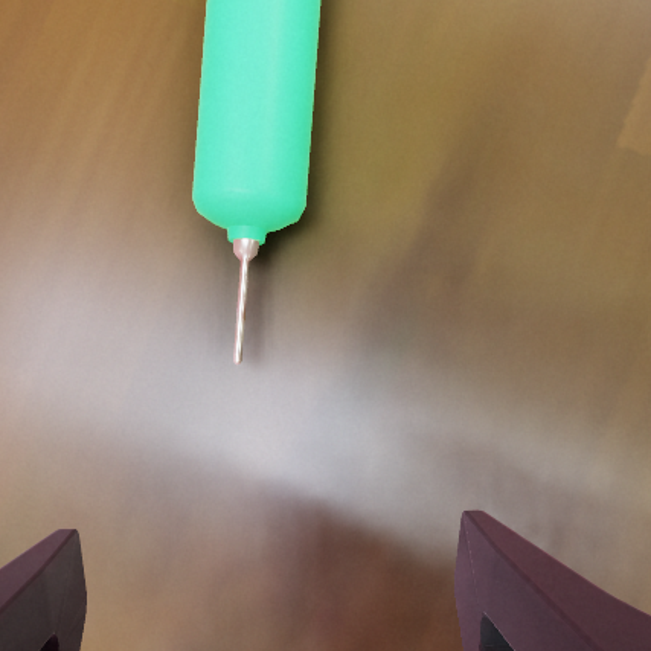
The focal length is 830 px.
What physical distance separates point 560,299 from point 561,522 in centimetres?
5.6

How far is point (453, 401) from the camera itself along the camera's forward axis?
0.212 m

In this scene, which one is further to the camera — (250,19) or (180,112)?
(180,112)

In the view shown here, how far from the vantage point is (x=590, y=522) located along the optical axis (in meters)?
0.206

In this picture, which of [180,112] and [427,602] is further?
[180,112]

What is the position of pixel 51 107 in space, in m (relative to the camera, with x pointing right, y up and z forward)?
(-0.078, 0.062, 0.232)

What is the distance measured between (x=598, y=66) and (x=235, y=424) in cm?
13.2

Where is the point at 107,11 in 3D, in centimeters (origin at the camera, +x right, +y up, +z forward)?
(-6.2, 8.9, 23.3)

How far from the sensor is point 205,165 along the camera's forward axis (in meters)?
0.199

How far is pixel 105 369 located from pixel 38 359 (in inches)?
0.77

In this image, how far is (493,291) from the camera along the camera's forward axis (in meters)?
0.215

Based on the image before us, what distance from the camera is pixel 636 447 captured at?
0.680 feet

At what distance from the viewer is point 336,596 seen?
0.209 m

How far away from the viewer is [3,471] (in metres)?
0.221

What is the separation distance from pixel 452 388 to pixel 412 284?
0.029 meters

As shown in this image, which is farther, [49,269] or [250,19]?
[49,269]

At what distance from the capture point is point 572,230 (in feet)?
0.705
